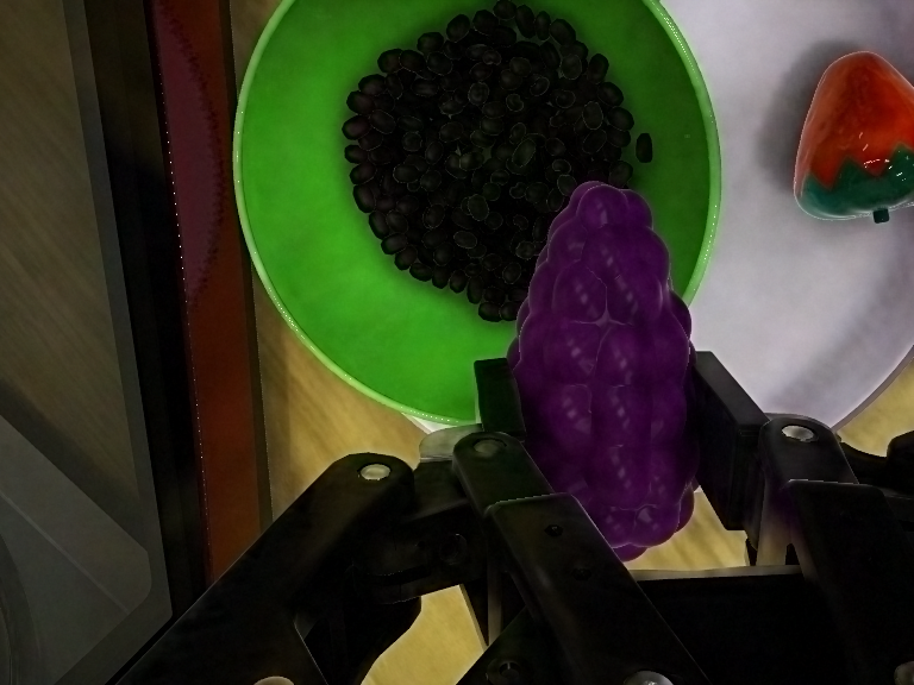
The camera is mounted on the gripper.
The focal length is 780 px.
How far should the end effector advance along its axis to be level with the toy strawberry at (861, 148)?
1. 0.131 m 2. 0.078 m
2

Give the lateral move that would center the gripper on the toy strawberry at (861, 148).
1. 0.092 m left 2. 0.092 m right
2

